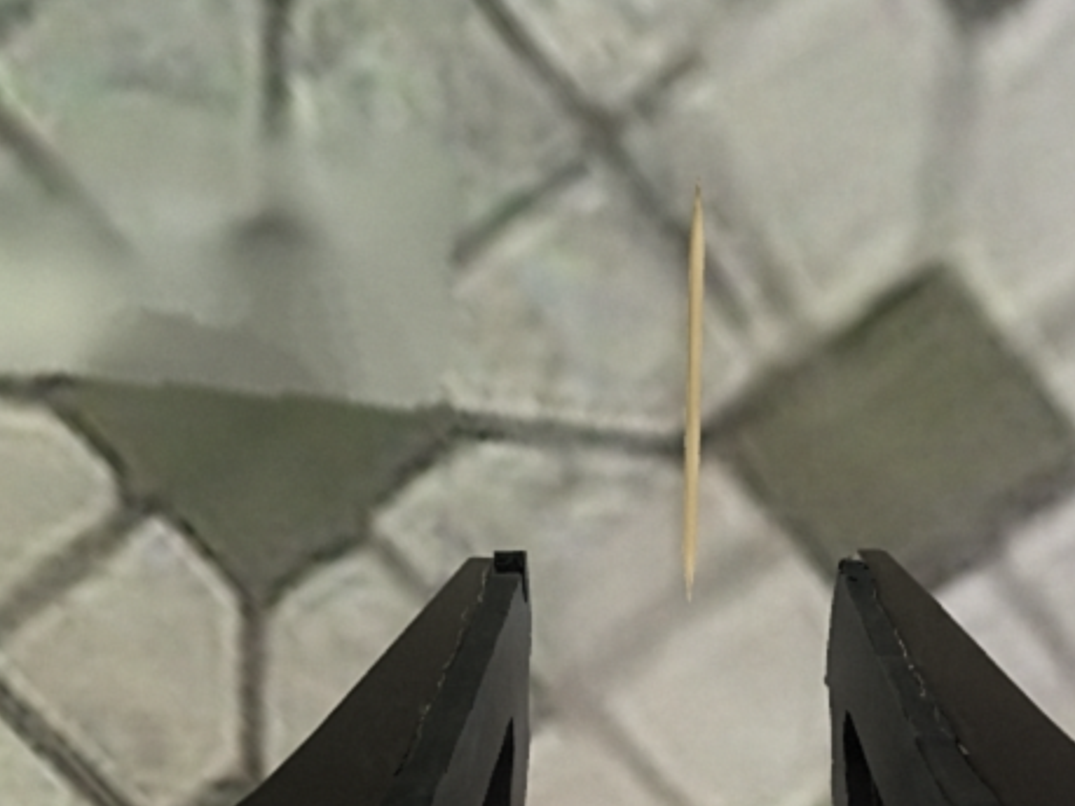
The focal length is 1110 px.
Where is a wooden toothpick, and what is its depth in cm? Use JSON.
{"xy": [694, 298], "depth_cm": 15.1}
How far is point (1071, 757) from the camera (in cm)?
6.3
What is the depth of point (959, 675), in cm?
7.4
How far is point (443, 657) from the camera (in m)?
0.078
